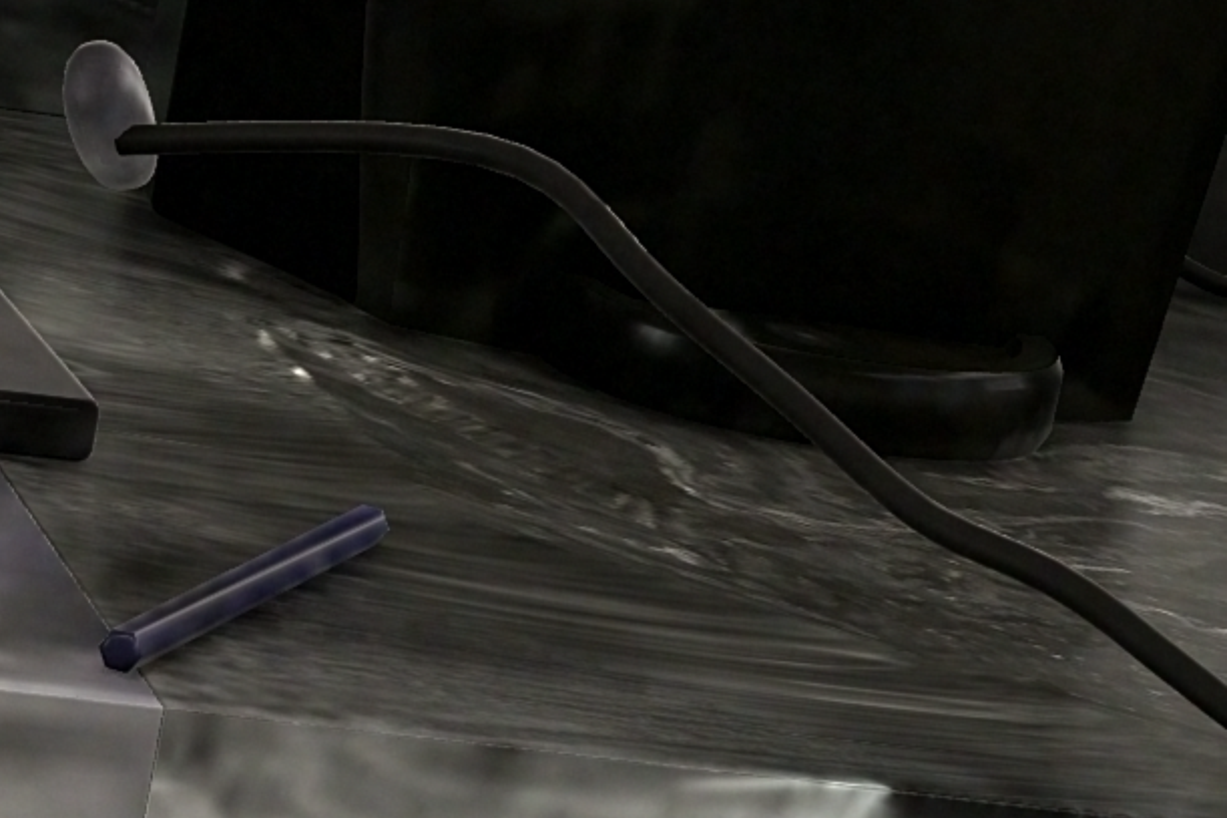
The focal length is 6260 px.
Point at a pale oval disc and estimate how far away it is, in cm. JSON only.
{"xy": [111, 103], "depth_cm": 152.4}
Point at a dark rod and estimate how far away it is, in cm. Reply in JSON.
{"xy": [125, 640], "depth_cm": 119.0}
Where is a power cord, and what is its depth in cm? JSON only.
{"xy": [818, 427], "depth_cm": 136.0}
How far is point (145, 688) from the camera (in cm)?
118.7
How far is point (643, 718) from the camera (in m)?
1.232
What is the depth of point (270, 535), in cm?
132.5
